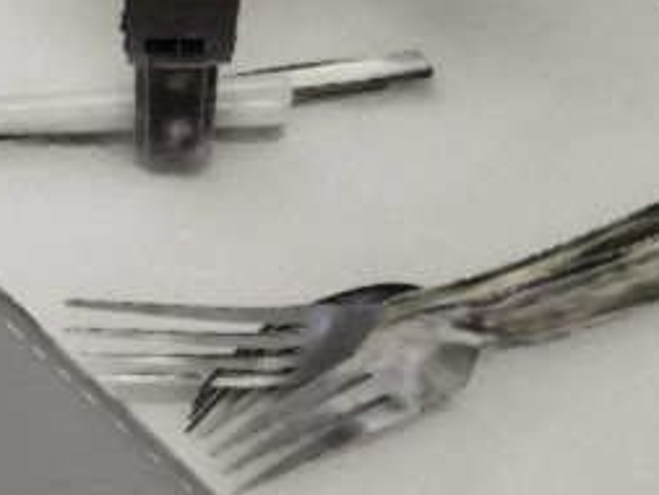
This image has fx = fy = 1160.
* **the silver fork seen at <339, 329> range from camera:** 25.5 cm
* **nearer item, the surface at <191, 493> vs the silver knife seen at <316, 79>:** the surface at <191, 493>
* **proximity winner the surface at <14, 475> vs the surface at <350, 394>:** the surface at <14, 475>
